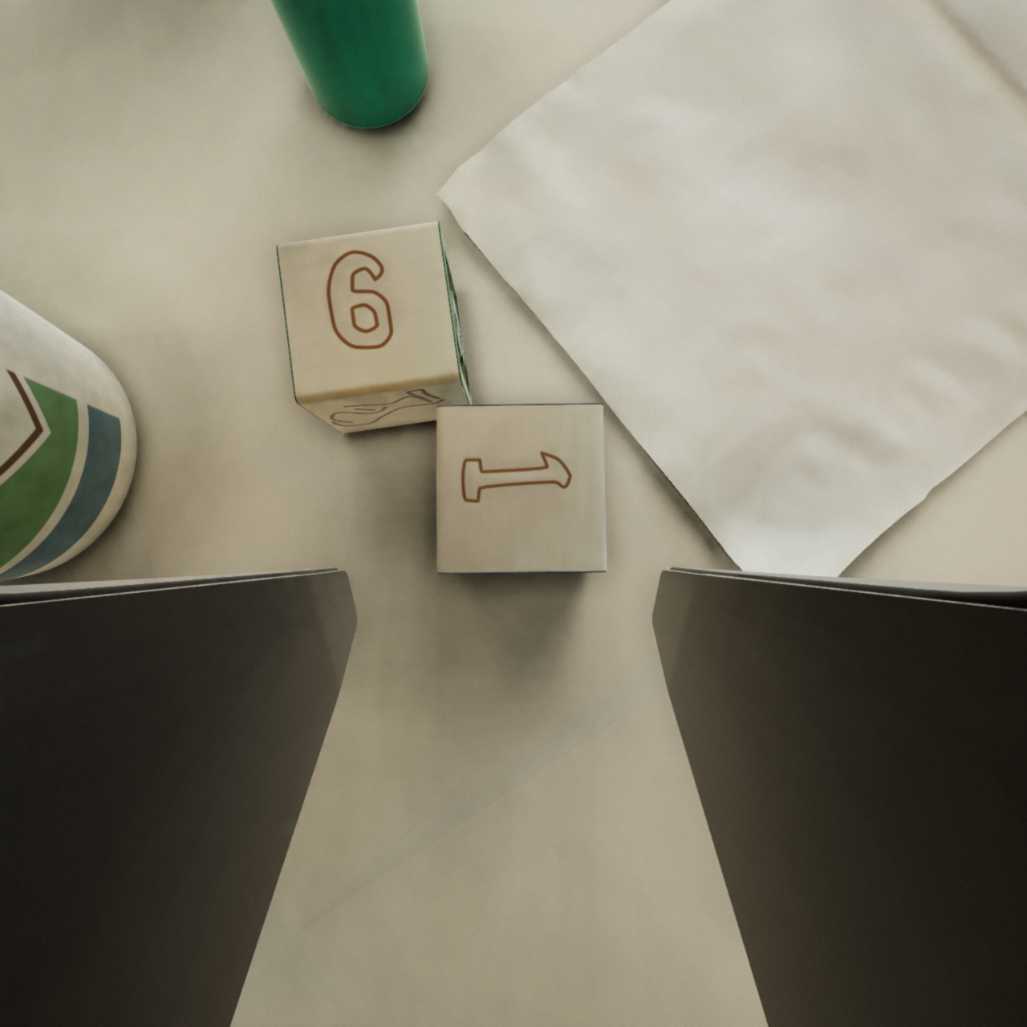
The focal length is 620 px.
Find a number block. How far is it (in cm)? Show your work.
Location: (525, 487)
Edge pixels: (520, 403), (521, 573)
Size in pixels = sqrt((521 - 520)**2 + (573 - 403)**2) = 170 px
Real size ~ 3.0 cm
Depth = focal length * real size / size in pixels = 620 * 3.0 / 170 = 10.9 cm
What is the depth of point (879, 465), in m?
0.138
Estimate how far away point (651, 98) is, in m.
0.144
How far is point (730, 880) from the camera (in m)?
0.070
